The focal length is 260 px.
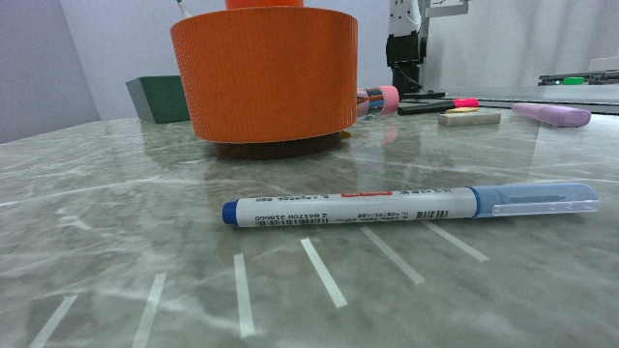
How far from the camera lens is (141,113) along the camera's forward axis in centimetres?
56.8

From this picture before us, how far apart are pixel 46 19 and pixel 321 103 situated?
731 millimetres

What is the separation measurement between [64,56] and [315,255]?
2.647ft

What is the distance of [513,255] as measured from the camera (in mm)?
76

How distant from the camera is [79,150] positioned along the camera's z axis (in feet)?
0.94

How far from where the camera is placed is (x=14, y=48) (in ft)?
1.45

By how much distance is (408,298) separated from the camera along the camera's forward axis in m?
0.06

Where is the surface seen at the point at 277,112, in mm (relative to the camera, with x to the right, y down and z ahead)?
(-21, -40, 168)

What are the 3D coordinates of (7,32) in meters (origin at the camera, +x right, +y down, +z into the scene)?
(-0.508, -0.238, 0.433)

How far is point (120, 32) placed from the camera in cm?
66.7

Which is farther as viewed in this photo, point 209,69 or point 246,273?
point 209,69

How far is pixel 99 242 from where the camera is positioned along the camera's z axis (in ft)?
0.33

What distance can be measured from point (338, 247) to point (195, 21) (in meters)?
0.16

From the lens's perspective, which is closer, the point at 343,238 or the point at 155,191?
the point at 343,238

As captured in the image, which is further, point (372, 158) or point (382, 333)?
point (372, 158)

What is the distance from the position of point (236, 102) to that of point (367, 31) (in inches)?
34.48

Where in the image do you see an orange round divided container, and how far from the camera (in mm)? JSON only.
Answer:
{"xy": [268, 82], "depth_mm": 161}

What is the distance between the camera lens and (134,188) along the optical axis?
15.6 centimetres
